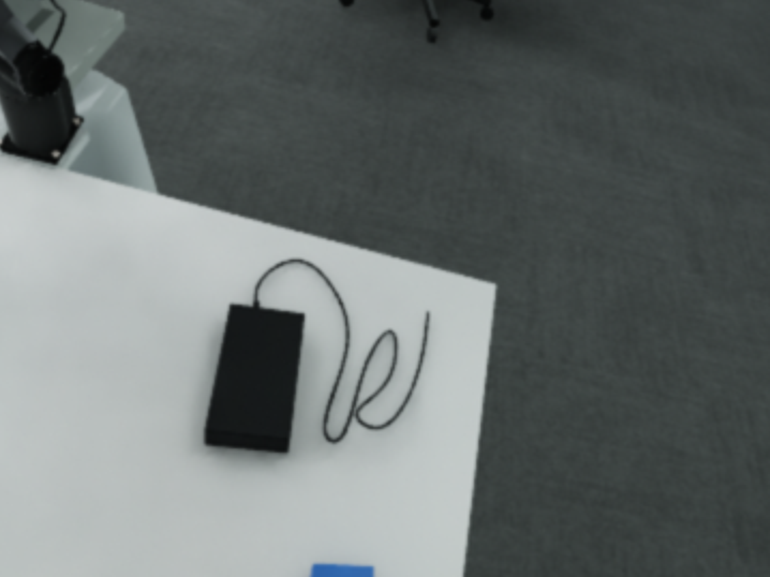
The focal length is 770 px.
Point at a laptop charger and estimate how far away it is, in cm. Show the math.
Position in the image: (264, 335)
Opposite edges: (216, 371), (297, 380)
Apparent span = √((297 − 216)² + (380 − 371)²) = 81 px
Actual span ≈ 8.9 cm
Distance from the camera = focal length × actual span ÷ apparent span = 770 × 8.9 ÷ 81 = 84.6 cm
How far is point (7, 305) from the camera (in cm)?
88.9
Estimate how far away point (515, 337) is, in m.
2.097
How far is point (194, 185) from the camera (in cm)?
218.7
